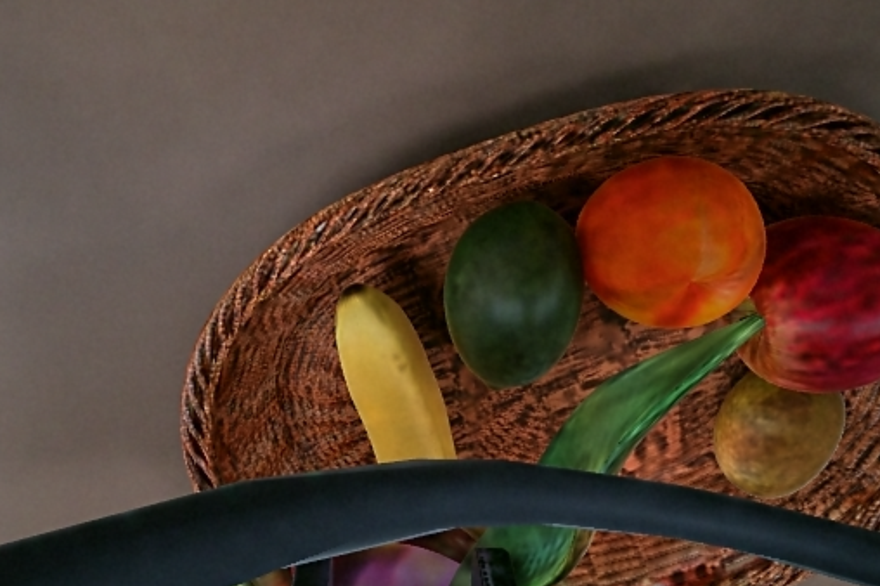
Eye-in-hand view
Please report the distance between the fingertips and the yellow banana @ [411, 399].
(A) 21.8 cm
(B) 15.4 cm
(B)
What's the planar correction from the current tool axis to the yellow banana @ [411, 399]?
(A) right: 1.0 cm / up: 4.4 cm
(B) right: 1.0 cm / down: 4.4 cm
(B)
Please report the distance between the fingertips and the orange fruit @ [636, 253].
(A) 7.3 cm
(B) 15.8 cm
(B)
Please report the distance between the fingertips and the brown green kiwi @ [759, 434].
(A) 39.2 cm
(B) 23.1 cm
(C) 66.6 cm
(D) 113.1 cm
(B)
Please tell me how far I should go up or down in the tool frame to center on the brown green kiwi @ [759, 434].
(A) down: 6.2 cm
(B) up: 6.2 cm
(A)
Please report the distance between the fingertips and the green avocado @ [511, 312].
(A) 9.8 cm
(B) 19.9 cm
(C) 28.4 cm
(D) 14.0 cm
(D)
